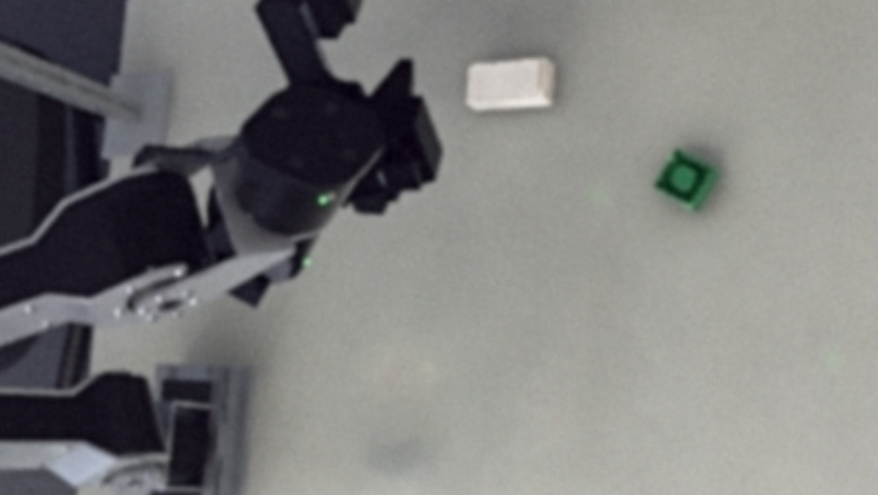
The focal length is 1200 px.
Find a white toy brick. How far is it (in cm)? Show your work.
Pixel: (535, 85)
Opposite edges: (468, 87), (554, 80)
Span in pixels = sqrt((554 - 468)^2 + (87 - 80)^2) = 86 px
Actual span: about 6.6 cm
Distance = focal length * actual span / span in pixels = 1200 * 6.6 / 86 = 92.1 cm
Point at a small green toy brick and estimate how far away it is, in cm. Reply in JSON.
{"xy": [695, 174], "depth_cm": 82.6}
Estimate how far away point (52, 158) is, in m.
1.580
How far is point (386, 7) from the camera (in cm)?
100.9
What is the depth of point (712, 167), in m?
0.820
